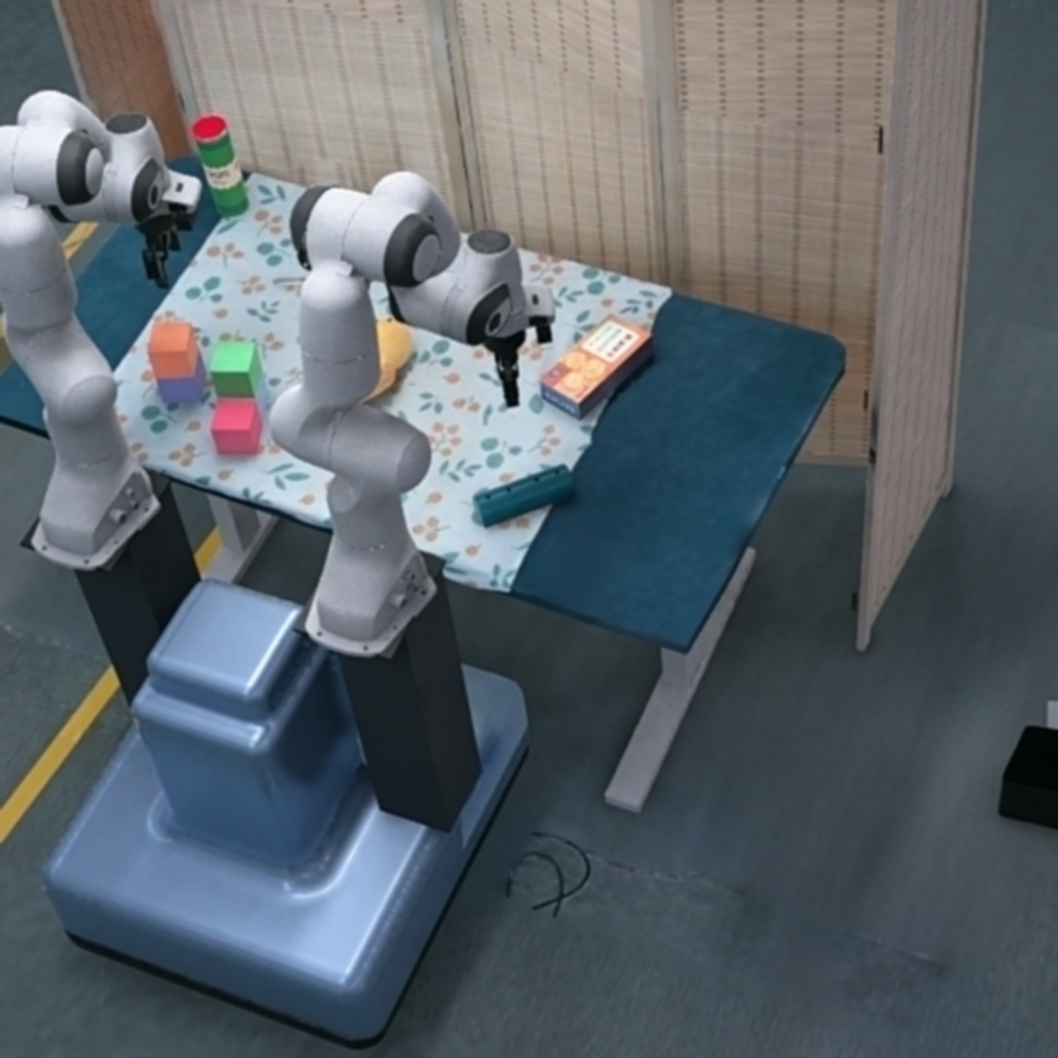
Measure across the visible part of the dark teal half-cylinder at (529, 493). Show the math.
Actual size: about 17.4 cm
Opposite edges: (476, 513), (571, 478)
Apparent size = sqrt((571 - 476)^2 + (513 - 478)^2) = 101 px
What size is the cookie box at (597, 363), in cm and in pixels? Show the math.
Actual size: about 21.1 cm
Opposite edges: (553, 406), (637, 327)
Apparent size = sqrt((637 - 553)^2 + (406 - 327)^2) = 115 px
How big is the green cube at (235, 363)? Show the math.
Actual size: about 9.8 cm
Opposite edges: (234, 398), (237, 342)
Apparent size = sqrt((237 - 234)^2 + (398 - 342)^2) = 56 px
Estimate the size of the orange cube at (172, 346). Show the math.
Actual size: about 9.9 cm
Opposite edges: (172, 322), (172, 378)
Apparent size = 378 - 322 = 56 px
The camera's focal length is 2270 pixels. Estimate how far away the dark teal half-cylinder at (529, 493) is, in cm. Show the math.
Depth = focal length * actual size / apparent size = 2270 * 17.4 / 101 = 391.1 cm
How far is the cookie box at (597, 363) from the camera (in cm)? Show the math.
Depth = focal length * actual size / apparent size = 2270 * 21.1 / 115 = 416.5 cm
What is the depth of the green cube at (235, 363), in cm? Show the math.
Depth = focal length * actual size / apparent size = 2270 * 9.8 / 56 = 397.2 cm
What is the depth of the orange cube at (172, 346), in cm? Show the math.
Depth = focal length * actual size / apparent size = 2270 * 9.9 / 56 = 401.3 cm
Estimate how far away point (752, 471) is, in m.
3.903
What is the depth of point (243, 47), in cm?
443.0
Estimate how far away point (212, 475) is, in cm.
400.6
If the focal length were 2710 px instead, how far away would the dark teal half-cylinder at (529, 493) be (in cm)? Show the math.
Depth = focal length * actual size / apparent size = 2710 * 17.4 / 101 = 466.9 cm
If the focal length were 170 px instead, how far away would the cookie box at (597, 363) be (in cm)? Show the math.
Depth = focal length * actual size / apparent size = 170 * 21.1 / 115 = 31.2 cm
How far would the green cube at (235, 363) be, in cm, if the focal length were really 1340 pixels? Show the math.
Depth = focal length * actual size / apparent size = 1340 * 9.8 / 56 = 234.5 cm
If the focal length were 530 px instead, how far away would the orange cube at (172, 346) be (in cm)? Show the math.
Depth = focal length * actual size / apparent size = 530 * 9.9 / 56 = 93.7 cm
